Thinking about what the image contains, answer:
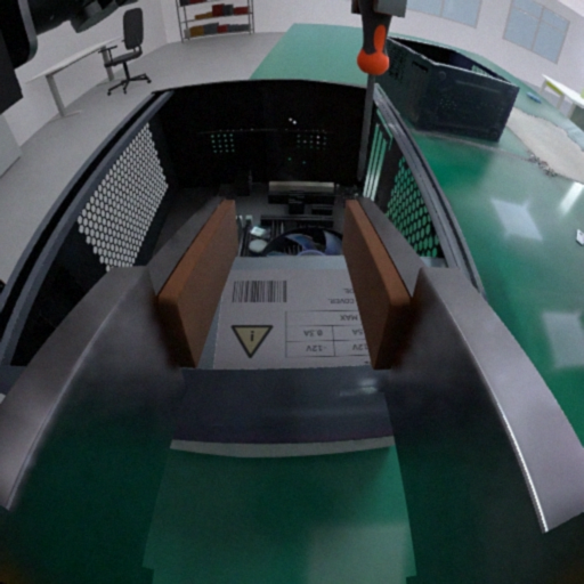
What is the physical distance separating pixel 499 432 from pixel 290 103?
38.1 cm

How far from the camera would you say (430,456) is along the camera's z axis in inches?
1.16

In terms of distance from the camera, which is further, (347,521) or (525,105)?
(525,105)

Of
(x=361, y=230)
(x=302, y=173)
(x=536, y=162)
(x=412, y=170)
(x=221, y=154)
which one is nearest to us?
(x=361, y=230)

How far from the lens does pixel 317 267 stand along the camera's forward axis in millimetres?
149

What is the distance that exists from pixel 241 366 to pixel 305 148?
1.099 ft

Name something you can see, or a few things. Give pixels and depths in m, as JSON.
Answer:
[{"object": "orange screwdriver", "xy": [370, 63], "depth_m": 0.132}, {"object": "black open computer case", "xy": [423, 81], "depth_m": 0.479}]

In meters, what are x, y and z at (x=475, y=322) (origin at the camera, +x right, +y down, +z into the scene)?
(0.019, 0.003, 0.028)

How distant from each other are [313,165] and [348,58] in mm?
950

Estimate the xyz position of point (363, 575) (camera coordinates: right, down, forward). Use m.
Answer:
(0.061, 0.242, 0.174)

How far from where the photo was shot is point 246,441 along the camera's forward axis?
3.66 inches

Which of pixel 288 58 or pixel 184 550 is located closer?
pixel 184 550

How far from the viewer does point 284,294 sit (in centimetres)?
14.0

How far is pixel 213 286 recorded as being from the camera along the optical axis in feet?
0.198

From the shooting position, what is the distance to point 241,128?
346 millimetres

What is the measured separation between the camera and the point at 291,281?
144mm

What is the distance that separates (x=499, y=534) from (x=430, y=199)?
180 millimetres

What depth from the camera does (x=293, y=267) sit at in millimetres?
149
